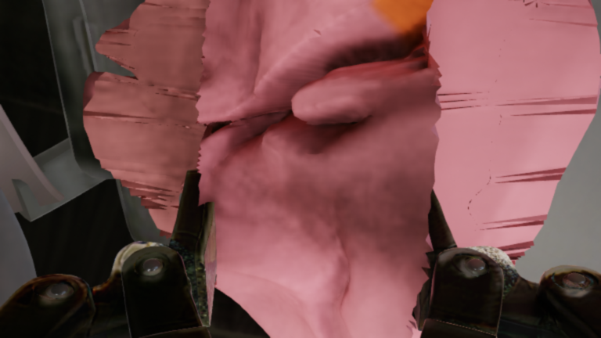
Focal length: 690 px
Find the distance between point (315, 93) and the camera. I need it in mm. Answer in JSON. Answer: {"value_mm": 142}
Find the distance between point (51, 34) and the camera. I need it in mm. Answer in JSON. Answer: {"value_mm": 354}
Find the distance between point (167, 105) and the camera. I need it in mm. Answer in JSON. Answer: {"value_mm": 197}
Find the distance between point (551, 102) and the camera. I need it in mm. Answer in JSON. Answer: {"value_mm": 202}
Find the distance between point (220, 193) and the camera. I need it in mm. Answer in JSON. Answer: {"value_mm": 161}
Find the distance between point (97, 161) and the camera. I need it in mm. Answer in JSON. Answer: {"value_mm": 396}
